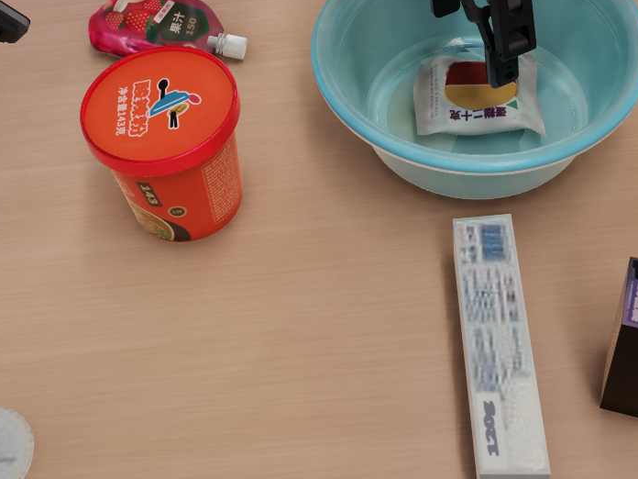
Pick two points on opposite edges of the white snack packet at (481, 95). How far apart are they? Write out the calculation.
Physical size ≈ 9.5 cm
Opposite edges: (413, 96), (536, 95)
Size in the image = √((536 − 413)² + (96 − 95)²) = 123 px
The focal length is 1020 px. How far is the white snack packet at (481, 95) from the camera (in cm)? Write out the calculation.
Distance from the camera = focal length × physical size / size in the image = 1020 × 9.5 / 123 = 78.8 cm
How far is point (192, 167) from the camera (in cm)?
70.0
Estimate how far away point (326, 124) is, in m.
0.83
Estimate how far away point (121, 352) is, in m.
0.71
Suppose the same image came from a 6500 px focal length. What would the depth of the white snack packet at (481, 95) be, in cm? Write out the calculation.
Distance from the camera = focal length × physical size / size in the image = 6500 × 9.5 / 123 = 502.0 cm
